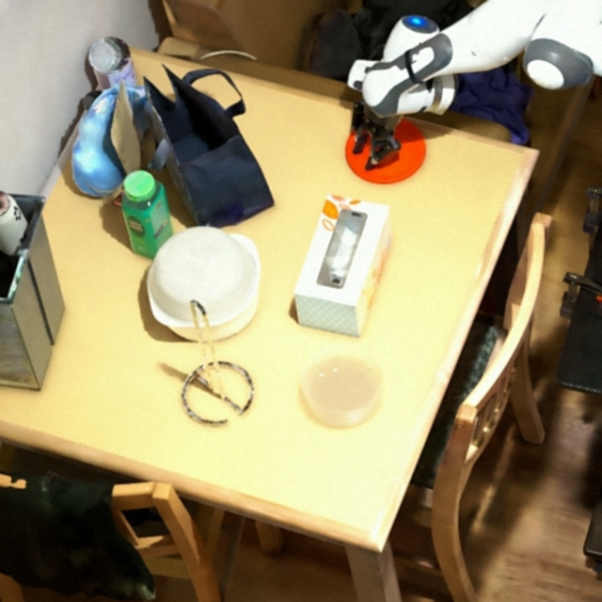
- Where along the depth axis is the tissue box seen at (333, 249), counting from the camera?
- 4.47 metres
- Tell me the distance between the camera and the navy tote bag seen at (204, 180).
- 4.53 metres
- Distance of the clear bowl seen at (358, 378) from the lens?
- 4.45 metres
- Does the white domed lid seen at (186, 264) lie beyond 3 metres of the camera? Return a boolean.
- true
